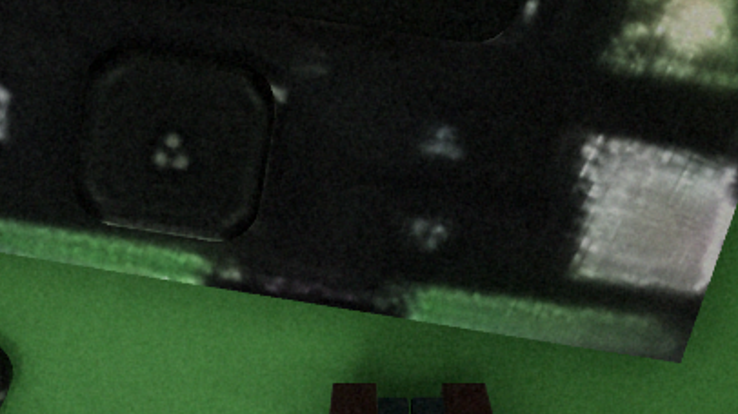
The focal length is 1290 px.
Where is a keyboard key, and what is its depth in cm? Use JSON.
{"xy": [131, 155], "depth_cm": 11.5}
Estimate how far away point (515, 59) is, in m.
0.12
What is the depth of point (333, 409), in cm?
12.3
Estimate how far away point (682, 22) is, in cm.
11.3
